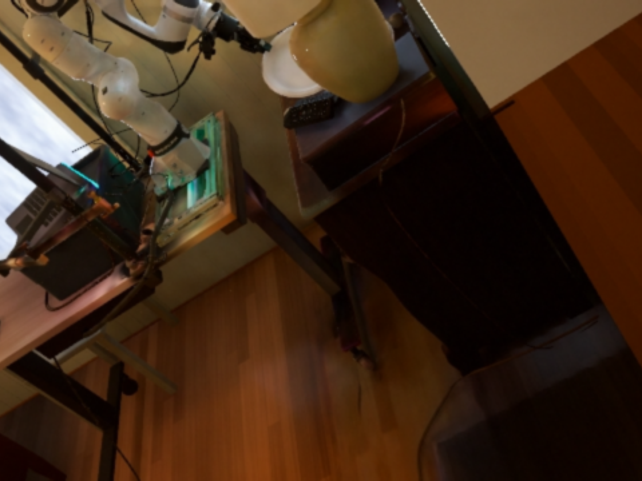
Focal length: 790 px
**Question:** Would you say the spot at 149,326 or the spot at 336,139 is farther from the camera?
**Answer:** The spot at 149,326.

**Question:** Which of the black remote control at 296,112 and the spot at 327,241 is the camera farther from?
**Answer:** The spot at 327,241.

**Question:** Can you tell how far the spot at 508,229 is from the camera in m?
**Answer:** 2.12 metres.

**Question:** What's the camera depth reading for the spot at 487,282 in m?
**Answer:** 2.23 metres.

